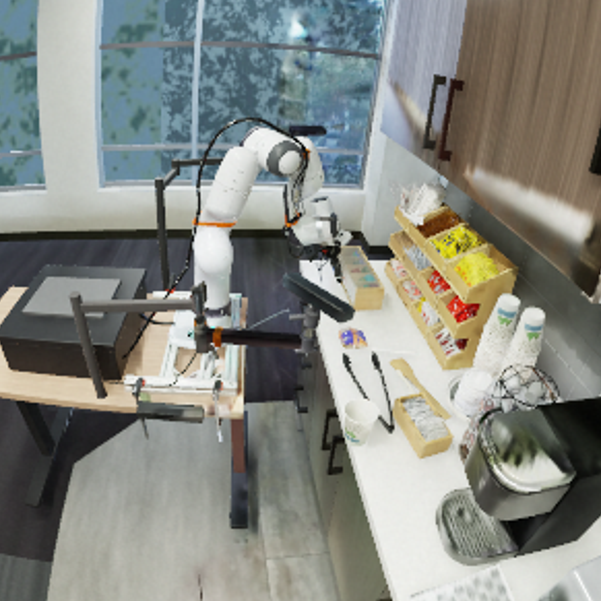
Query: the camera and the coffee maker at (552, 455) more than 1.5 m apart? Reply YES or NO.
Result: NO
Query: Please estimate how far the coffee maker at (552, 455) lies from the spot at (147, 471). Use m. A rough figure will do. Digits only.
Result: 1.8
Query: Does the spot at (89, 552) or the spot at (263, 294) sit farther from the camera?
Result: spot at (263, 294)
Query: depth of the spot at (147, 471)
Use m. A rough figure will do. Digits only.
Result: 1.9
